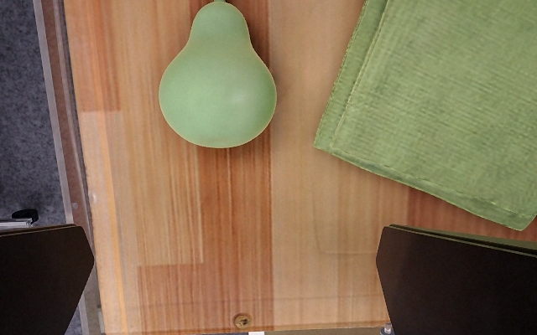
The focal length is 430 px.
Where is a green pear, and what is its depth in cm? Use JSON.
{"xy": [237, 95], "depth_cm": 14.0}
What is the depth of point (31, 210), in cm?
79.5
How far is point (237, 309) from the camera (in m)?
0.202
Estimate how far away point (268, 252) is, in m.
0.196
